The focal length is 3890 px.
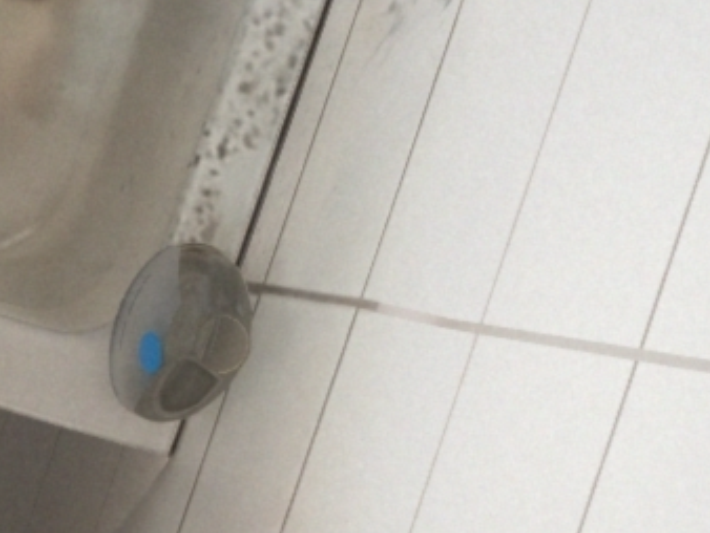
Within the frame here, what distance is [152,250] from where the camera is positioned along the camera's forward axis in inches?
78.88

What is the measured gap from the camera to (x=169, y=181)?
2022mm

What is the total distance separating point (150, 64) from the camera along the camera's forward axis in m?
2.154

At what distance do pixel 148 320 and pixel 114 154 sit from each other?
0.302 meters

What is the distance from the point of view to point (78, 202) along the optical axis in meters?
2.200

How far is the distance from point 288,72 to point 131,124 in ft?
0.585

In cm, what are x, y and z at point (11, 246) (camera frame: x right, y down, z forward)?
(-19.7, -1.1, 222.6)

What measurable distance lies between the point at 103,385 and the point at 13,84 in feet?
1.089

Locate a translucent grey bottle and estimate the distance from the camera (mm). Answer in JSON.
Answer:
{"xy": [206, 311], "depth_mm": 1818}

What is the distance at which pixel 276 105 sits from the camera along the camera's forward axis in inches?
78.51

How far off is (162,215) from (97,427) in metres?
0.117

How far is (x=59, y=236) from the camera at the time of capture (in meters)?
2.196

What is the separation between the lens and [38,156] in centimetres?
225.2

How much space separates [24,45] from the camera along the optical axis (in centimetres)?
226.2

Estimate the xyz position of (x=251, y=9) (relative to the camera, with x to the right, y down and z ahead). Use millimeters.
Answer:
(-53, -132, 1991)
